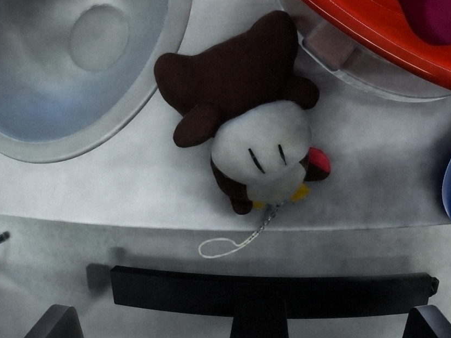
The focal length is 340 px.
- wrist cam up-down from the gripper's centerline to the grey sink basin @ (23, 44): Up: 10.3cm
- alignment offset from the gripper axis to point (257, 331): Right: 1.5cm, then down: 24.7cm
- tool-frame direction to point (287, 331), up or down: Down
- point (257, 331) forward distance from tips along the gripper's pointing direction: 29.6cm
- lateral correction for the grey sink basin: Left
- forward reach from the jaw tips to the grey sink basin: 12.9cm
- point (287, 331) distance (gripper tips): 38.9cm
